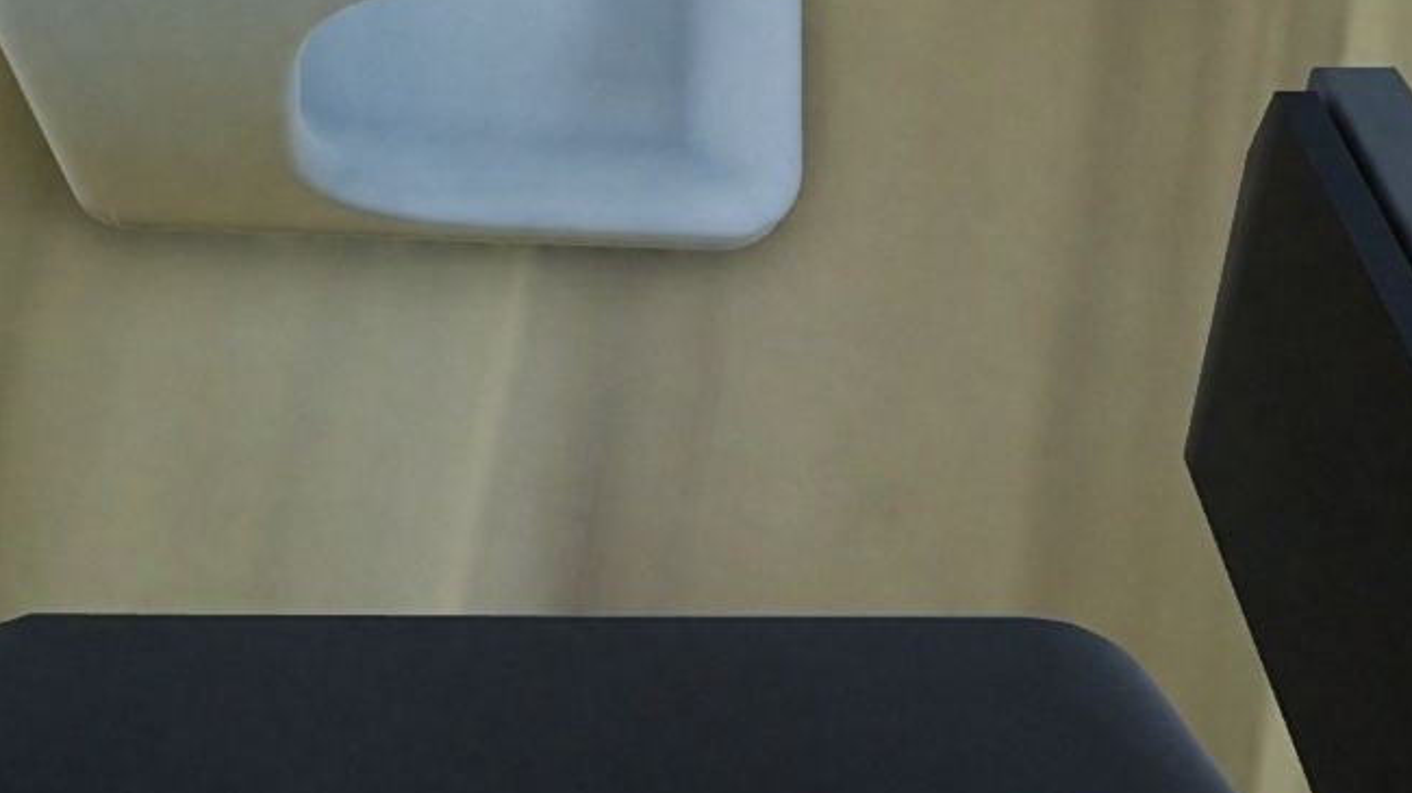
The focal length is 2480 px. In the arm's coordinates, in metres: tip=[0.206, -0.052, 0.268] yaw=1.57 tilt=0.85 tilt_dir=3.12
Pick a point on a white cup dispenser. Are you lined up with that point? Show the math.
White cup dispenser: at (596, 98)
Going straight down, the gripper lands at: (360, 568)
Offset right in the image ≈ 0.042 m
Offset up in the image ≈ 0.082 m
Image right, in the arm's axes = (cos(yaw), sin(yaw)) = (cos(1.57), sin(1.57)) = (0.001, 1.000)
Image up, in the arm's axes = (-sin(yaw), cos(yaw)) = (-1.000, 0.001)
Move = offset right × image right + offset up × image up = 0.042 × (0.001, 1.000) + 0.082 × (-1.000, 0.001) = (-0.082, 0.042) m
Goal = tip + move = (0.206, -0.052) + (-0.082, 0.042) = (0.124, -0.010) m
Length of the move = √((-0.082)² + 0.042²) = 0.092 m
Lined up (within 0.02 m)? 0.092 ≥ 0.02, so no
